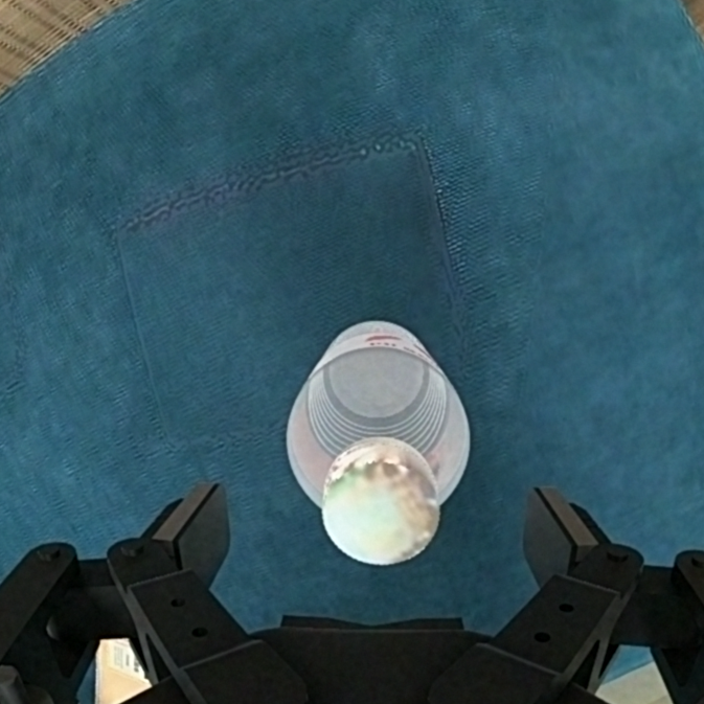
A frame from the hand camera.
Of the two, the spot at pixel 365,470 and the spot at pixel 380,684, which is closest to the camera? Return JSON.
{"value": "spot at pixel 380,684"}

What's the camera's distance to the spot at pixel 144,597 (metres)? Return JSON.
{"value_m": 0.075}

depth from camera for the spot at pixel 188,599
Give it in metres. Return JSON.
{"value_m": 0.076}

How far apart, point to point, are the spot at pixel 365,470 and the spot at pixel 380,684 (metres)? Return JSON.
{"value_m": 0.068}

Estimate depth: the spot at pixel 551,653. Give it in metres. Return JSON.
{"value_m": 0.061}

